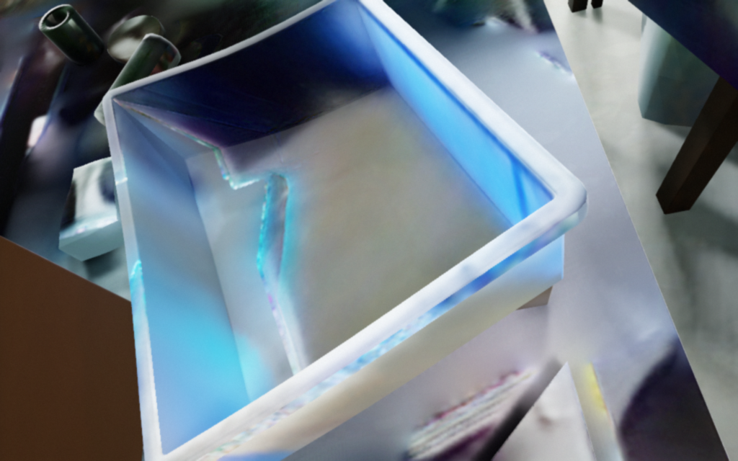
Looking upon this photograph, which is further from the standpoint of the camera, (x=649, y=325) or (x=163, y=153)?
(x=163, y=153)

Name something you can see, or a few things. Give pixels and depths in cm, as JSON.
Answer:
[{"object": "dark collar", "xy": [91, 48], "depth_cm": 50.6}, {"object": "blue bin", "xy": [403, 240], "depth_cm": 29.8}]

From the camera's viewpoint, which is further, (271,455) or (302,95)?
(302,95)

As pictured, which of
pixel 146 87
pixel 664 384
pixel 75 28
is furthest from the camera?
pixel 75 28

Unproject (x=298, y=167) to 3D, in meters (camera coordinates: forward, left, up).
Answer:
(0.372, 0.052, 0.047)

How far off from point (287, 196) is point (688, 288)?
2.569 ft

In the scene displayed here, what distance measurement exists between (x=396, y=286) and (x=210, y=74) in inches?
8.04

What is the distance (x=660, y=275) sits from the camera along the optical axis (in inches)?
34.30

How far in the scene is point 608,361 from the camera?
0.934 feet

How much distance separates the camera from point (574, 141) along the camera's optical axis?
0.352 meters

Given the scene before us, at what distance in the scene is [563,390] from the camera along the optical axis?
265 millimetres

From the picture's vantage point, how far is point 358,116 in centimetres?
36.9

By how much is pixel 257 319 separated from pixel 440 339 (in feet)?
0.441

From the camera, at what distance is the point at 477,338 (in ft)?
1.006

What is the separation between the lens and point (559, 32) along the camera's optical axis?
1.159 m

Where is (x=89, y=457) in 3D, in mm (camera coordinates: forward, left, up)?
(278, 154, -125)

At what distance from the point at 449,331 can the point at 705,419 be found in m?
0.152

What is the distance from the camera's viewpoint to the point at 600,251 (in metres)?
0.313
